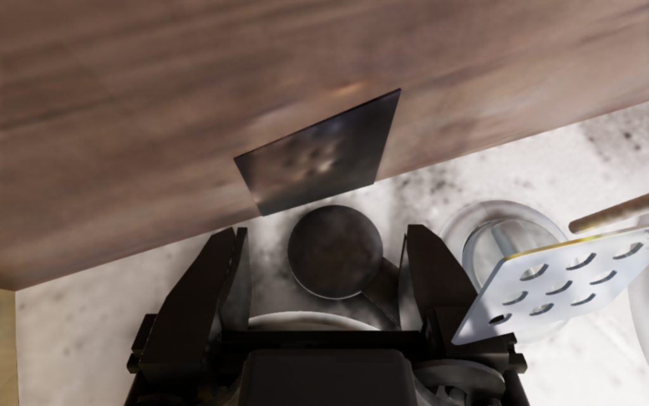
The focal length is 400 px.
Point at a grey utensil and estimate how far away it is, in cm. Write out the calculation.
Location: (354, 248)
Edges: (338, 299), (371, 220)
Span in pixels = √((371 - 338)² + (299 - 220)²) = 86 px
Actual span ≈ 3.2 cm
Depth = focal length · actual span / span in pixels = 400 · 3.2 / 86 = 14.9 cm
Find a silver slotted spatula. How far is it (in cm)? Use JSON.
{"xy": [549, 274], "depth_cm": 6.7}
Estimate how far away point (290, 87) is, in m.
0.088
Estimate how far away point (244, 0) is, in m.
0.064
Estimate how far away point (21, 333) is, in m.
0.143
